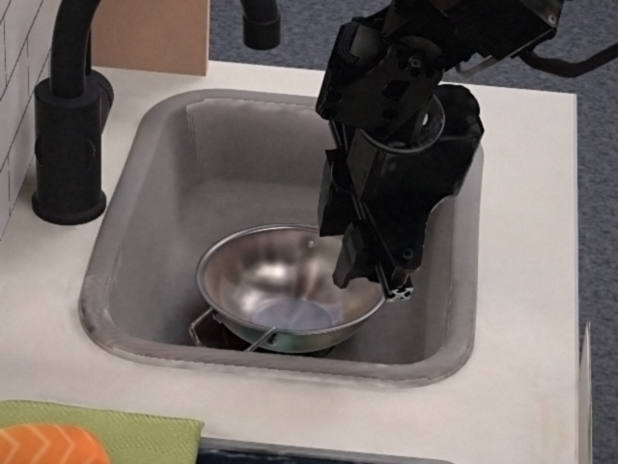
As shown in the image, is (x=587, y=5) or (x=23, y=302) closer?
(x=23, y=302)

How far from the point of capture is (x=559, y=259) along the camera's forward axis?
1075 mm

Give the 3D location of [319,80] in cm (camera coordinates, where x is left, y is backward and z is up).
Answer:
(-0.6, -120.9, 8.3)

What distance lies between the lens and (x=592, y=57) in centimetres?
84.0

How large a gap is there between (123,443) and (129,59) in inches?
13.06

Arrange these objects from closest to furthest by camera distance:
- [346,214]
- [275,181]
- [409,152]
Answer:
[409,152] → [346,214] → [275,181]

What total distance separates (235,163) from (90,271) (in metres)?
0.185

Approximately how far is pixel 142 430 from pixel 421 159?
0.166 meters

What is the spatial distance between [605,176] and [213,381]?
150.5 centimetres

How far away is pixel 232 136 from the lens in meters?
1.194

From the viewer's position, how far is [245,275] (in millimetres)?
1148

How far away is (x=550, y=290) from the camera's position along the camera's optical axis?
1.053 metres

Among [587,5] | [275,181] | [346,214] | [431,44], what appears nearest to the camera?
[431,44]

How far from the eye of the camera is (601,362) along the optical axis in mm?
2148

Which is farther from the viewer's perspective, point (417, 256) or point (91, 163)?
point (91, 163)

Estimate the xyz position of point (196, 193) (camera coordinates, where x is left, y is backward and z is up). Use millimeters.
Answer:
(61, -1206, 21)

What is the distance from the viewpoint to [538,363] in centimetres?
100.3

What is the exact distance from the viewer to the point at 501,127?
46.35 inches

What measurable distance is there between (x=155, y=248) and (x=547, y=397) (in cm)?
24.6

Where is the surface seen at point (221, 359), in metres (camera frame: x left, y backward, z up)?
(0.039, -0.988, -0.057)

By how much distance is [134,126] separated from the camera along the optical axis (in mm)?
1160

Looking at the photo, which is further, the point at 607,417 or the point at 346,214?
the point at 607,417

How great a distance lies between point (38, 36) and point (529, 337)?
0.968 ft
